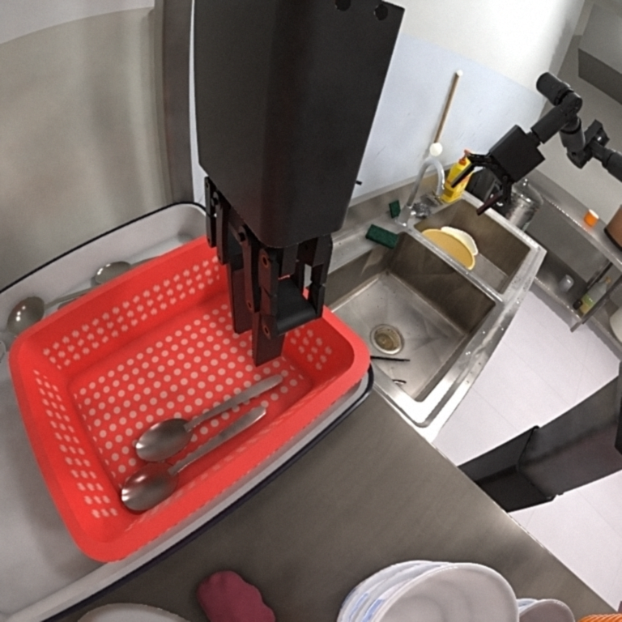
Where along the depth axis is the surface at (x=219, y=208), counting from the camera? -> 6.3 in
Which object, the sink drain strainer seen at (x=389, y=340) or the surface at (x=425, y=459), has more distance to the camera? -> the sink drain strainer seen at (x=389, y=340)
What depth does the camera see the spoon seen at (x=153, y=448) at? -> 9.8 in
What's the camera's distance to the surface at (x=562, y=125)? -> 17.8 in
